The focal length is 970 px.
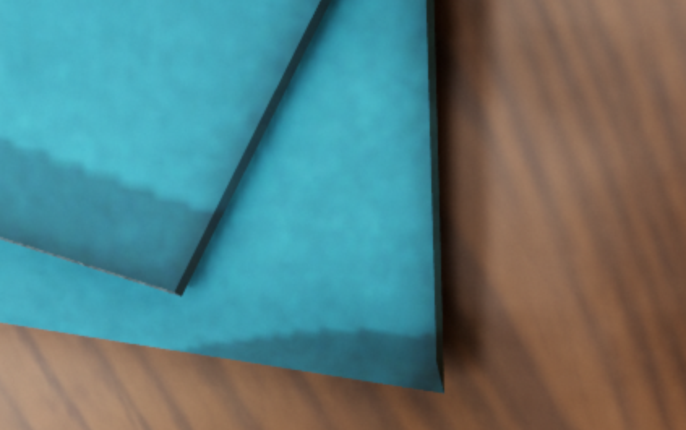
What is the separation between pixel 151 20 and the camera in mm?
128

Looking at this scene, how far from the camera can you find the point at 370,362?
14.6cm

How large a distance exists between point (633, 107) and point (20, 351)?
105mm

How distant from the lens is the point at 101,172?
5.26 inches

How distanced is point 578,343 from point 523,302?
11mm

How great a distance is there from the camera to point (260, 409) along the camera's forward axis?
0.525 feet

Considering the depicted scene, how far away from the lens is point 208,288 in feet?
0.468

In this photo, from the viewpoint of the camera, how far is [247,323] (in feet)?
0.473

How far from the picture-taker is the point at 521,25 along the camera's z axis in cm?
14.2

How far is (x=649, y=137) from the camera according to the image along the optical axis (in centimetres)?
14.4

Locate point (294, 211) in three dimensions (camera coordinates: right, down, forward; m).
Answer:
(-0.007, 0.000, 0.139)

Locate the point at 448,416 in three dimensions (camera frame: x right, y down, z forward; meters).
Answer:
(0.017, 0.033, 0.157)

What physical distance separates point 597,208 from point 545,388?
3.1 cm

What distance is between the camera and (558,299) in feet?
0.496

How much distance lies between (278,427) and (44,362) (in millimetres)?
40

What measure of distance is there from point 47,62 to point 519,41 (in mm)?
66

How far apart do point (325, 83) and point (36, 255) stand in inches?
1.92

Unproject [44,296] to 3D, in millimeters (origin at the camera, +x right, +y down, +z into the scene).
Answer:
(-44, 12, 144)
